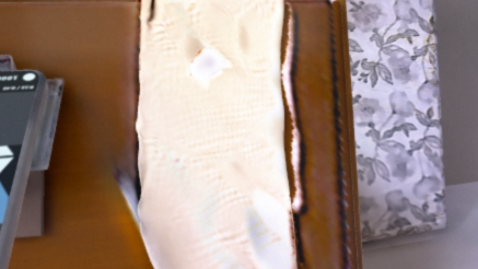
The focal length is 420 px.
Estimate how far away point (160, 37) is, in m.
0.31
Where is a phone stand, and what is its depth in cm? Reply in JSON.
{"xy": [31, 201], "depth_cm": 28.6}
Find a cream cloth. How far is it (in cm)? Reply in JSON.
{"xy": [212, 206], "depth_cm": 31.4}
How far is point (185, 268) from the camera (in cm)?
30.5
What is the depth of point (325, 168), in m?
0.34
